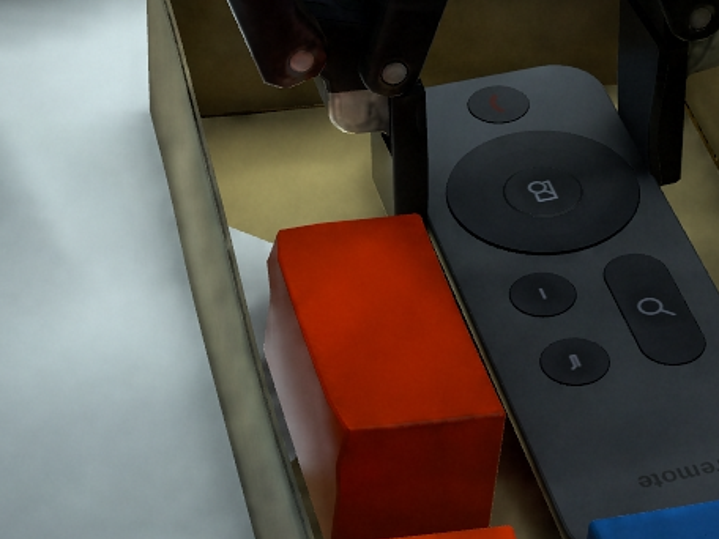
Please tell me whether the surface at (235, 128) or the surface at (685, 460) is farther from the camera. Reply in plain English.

The surface at (235, 128), it's more distant.

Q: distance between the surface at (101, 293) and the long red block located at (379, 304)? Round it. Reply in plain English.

Best guess: 3 inches.

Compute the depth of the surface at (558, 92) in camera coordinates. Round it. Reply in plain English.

I'd estimate 21 inches.

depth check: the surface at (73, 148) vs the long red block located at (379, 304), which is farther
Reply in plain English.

It would be the surface at (73, 148).

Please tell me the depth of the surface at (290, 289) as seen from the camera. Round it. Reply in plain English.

Estimated at 18 inches.

